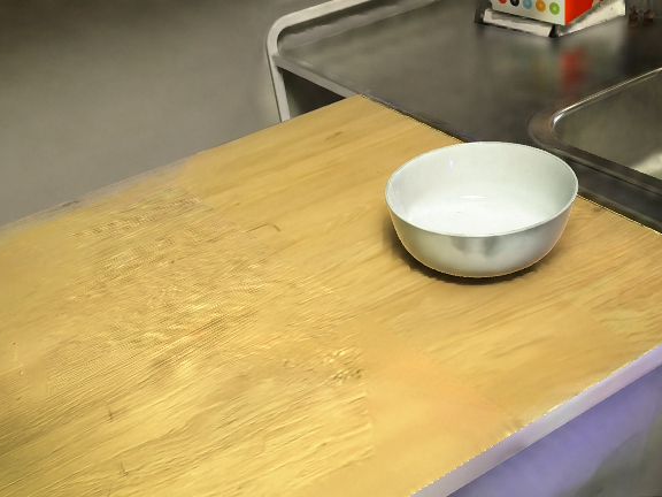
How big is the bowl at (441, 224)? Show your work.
Actual size ~ 15.8 cm
Edges: (388, 209), (571, 209)
Size in pixels = 571 - 388 = 183 px
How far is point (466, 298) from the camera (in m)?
0.57
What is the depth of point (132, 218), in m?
0.81
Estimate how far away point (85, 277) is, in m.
0.71
